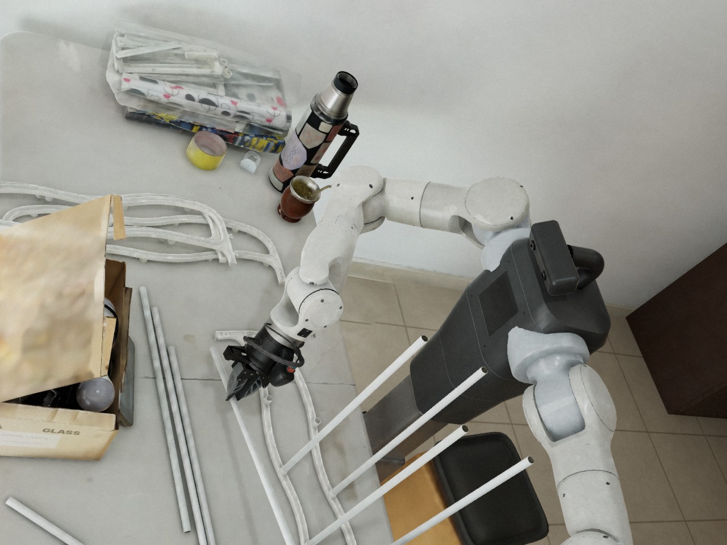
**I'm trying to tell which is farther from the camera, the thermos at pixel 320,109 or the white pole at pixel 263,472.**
The thermos

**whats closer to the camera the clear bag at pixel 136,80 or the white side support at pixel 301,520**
The white side support

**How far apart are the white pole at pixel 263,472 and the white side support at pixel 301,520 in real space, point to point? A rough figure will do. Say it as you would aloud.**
Twenty centimetres

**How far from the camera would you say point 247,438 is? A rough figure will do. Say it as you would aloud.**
One hundred thirty-five centimetres

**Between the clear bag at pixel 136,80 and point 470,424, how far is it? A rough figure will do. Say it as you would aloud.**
One hundred seventy centimetres

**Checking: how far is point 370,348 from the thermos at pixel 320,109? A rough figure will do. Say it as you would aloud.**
One hundred twenty-one centimetres

